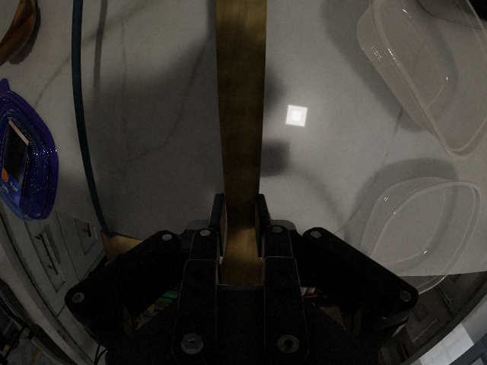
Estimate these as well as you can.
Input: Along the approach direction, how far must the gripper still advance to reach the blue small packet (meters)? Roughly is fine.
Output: 0.04 metres.
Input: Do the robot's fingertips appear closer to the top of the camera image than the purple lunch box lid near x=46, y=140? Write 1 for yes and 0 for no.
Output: 0.
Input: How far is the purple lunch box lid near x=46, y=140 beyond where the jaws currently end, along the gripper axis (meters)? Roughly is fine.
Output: 0.06 metres.
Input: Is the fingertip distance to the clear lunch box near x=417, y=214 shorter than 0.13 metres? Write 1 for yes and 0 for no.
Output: 0
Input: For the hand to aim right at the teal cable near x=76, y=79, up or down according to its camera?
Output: Up.
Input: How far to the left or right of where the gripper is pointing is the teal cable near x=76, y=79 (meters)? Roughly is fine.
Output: Left by 0.12 metres.
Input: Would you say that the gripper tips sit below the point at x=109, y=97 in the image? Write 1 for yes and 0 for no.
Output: 1.
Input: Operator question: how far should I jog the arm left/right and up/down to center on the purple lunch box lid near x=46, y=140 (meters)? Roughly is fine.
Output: Left by 0.22 metres, then up by 0.04 metres.
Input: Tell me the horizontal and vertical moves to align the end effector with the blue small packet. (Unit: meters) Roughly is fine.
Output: Left by 0.29 metres, then up by 0.03 metres.
